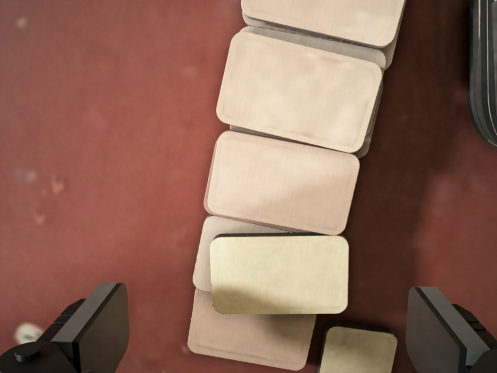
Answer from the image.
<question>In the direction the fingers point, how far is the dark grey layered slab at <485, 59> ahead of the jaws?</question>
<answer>1.8 cm</answer>
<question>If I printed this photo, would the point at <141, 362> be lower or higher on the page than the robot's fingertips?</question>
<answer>Lower</answer>
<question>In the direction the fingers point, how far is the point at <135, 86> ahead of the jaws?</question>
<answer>4.1 cm</answer>
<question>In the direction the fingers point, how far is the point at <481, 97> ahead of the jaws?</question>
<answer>2.2 cm</answer>
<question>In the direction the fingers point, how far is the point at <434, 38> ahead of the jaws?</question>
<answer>4.2 cm</answer>
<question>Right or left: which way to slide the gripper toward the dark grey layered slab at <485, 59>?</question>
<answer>Right</answer>
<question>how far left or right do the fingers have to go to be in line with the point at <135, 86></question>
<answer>5.0 cm to the left</answer>
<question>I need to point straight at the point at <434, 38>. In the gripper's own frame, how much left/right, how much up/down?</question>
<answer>6.0 cm to the right, 8.5 cm up</answer>
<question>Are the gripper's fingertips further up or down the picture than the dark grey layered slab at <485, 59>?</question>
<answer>Down</answer>
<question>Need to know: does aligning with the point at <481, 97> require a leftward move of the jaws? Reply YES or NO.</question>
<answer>NO</answer>
